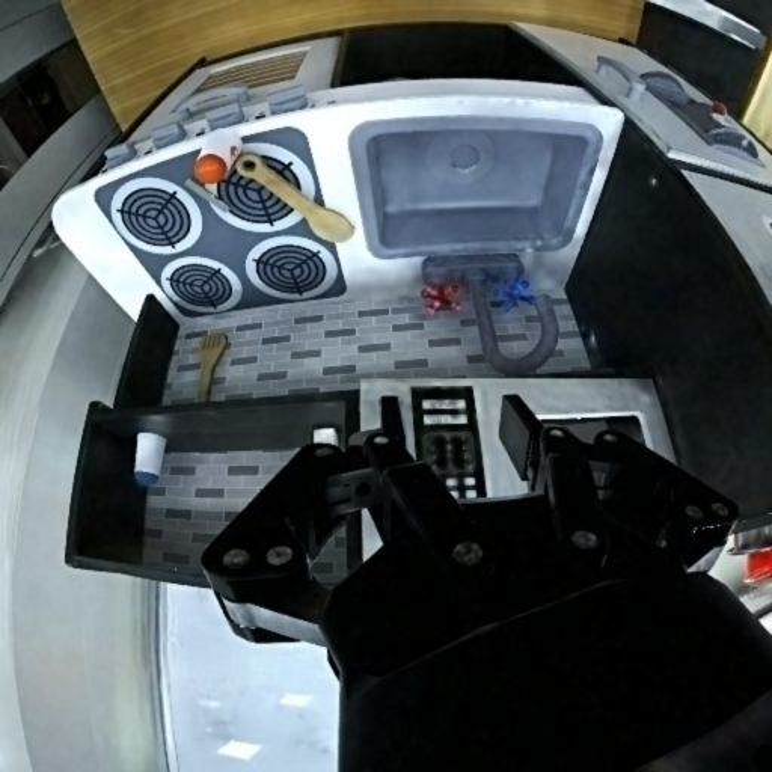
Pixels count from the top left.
- Determine if the end effector, advanced 10 centimeters along its pointing direction, would still be short of the faucet located at 537,358.
[1] Yes
[2] No
- 1
- What's the planar correction from the current tool axis to the sink basin located at 508,166?
[1] 12.7 centimeters to the left; 17.9 centimeters up
[2] 12.7 centimeters to the right; 17.9 centimeters up
[3] 12.7 centimeters to the right; 17.9 centimeters down
[4] 12.7 centimeters to the left; 17.9 centimeters down
- 2
- In a straight line, how far is the white container located at 151,468 from the fingertips?
[1] 36.1 centimeters
[2] 105.9 centimeters
[3] 61.8 centimeters
[4] 181.3 centimeters
- 1
- Which side would I find the fridge door located at 695,128 on relative to my fingers, left or right?
[1] right
[2] left
- 1
- gap between jaw tips and the wooden utensil located at 321,217?
[1] 30.3 centimeters
[2] 65.8 centimeters
- 1
